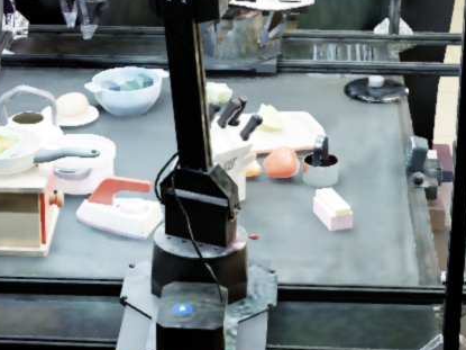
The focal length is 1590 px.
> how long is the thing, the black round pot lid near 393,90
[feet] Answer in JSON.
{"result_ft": 0.4}
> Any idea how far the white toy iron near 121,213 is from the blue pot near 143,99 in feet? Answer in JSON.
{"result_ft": 1.4}
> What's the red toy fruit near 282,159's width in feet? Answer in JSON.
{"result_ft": 0.2}
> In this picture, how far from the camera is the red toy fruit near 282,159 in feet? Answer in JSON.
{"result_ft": 8.1}
